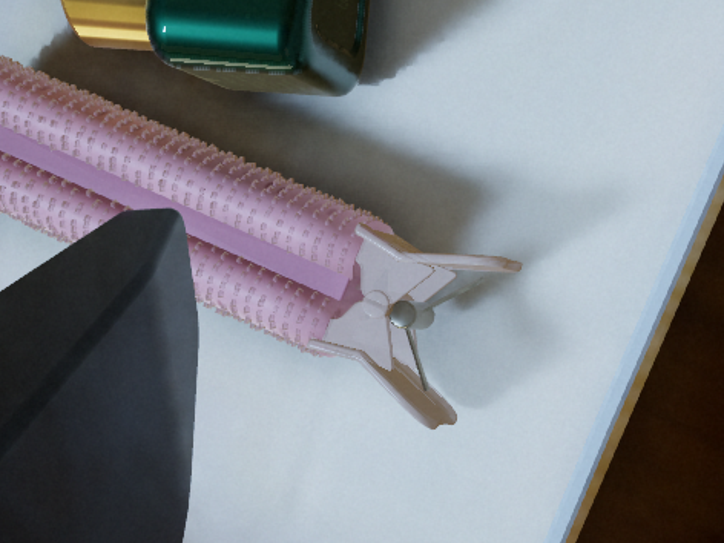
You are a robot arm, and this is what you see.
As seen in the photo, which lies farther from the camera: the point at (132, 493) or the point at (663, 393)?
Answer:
point at (663, 393)
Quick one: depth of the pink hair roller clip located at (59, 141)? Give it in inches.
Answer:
10.4
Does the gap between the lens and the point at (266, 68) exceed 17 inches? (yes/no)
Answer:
no
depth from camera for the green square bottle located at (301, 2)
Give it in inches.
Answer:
9.4
